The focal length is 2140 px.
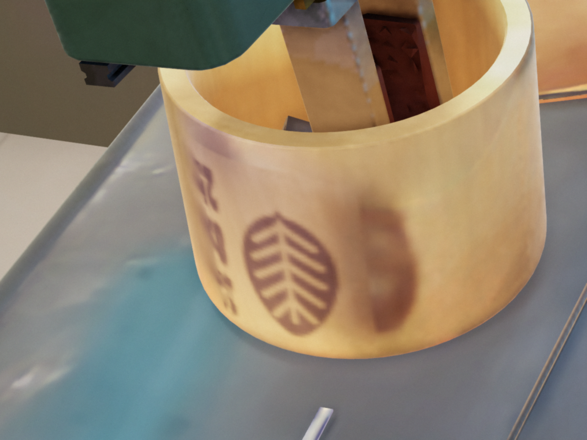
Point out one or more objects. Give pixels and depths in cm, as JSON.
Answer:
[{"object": "small white strip", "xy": [319, 426], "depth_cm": 48.0}]

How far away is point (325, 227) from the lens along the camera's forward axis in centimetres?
46.9

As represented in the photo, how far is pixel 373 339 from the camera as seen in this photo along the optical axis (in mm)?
488

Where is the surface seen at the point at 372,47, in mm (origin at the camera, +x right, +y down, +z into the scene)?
(18, -40, 496)

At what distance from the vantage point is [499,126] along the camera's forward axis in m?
0.47

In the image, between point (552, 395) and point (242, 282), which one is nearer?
point (552, 395)

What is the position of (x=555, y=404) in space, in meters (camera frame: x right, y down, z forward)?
(0.052, 0.037, 0.428)

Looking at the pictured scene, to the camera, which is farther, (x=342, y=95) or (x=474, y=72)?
(x=474, y=72)

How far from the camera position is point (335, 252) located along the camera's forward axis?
0.47 metres

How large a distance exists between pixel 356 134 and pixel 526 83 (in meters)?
0.04

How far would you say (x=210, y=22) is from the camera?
0.40 metres

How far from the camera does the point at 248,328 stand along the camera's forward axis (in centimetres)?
50.2

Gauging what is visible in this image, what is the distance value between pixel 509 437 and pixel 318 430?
0.166 ft

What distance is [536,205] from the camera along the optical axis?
500mm

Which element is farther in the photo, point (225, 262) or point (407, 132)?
point (225, 262)

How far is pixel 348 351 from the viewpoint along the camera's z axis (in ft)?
1.61

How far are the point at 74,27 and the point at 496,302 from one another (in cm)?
13.4

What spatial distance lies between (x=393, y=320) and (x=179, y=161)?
0.201 ft
